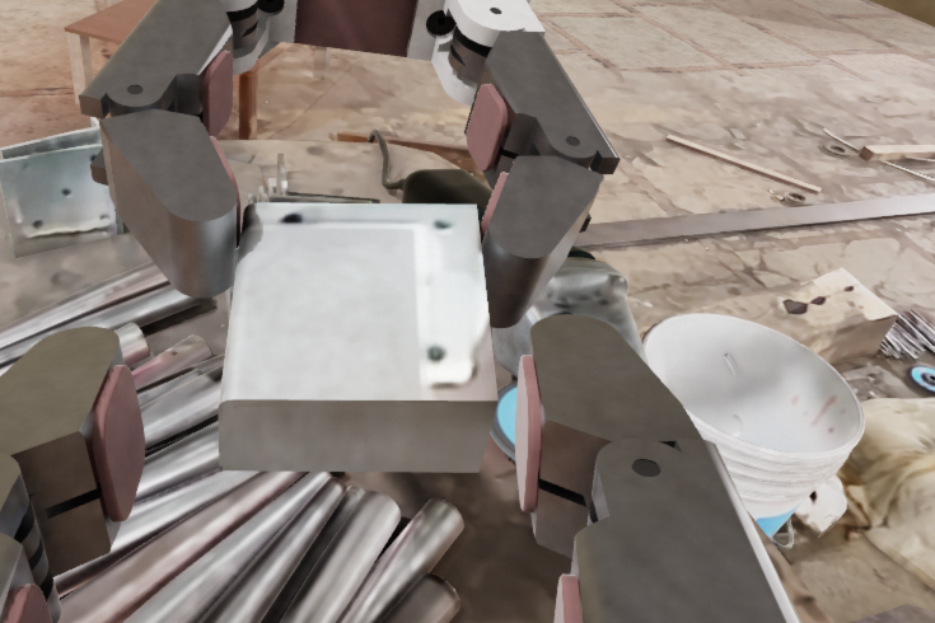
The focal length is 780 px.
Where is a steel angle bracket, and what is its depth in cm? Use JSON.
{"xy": [341, 361], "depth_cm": 20.8}
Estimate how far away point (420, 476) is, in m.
0.426
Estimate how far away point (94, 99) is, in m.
0.241
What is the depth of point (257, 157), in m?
0.695
